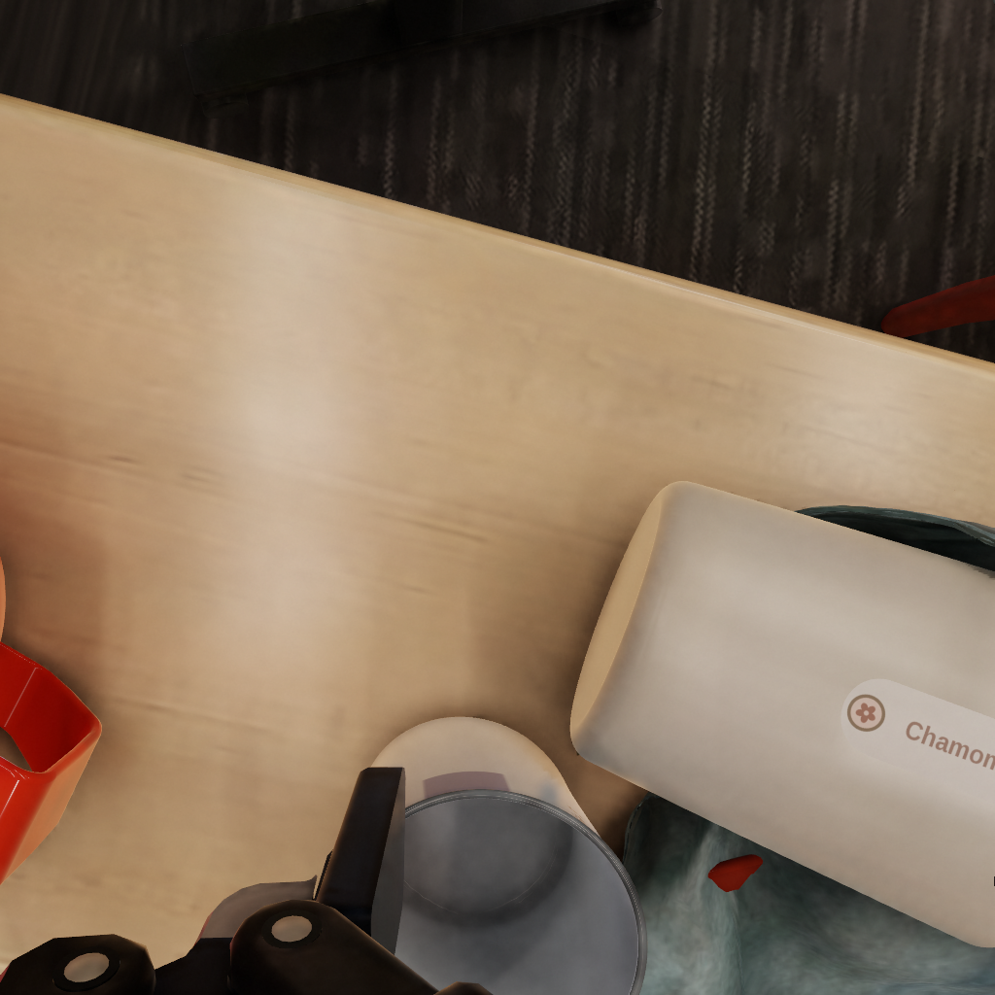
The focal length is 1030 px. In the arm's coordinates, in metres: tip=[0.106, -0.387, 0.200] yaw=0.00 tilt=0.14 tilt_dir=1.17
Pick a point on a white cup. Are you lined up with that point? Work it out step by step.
White cup: pixel (847, 687)
Going straight down, the gripper lands at: (563, 607)
Offset right in the image ≈ 0.056 m
Offset up in the image ≈ -0.003 m
Image right, in the arm's axes = (cos(yaw), sin(yaw)) = (cos(0.00), sin(0.00)) = (1.000, 0.000)
Image up, in the arm's axes = (-sin(yaw), cos(yaw)) = (0.000, 1.000)
Move = offset right · image right + offset up · image up = 0.056 · (1.000, 0.000) + (-0.003) · (0.000, 1.000) = (0.056, -0.003) m
Target = tip + move = (0.106, -0.387) + (0.056, -0.003) = (0.162, -0.390) m
Length of the move = √(0.056² + (-0.003)²) = 0.056 m
Lined up (within 0.02 m)? 0.056 ≥ 0.02, so no
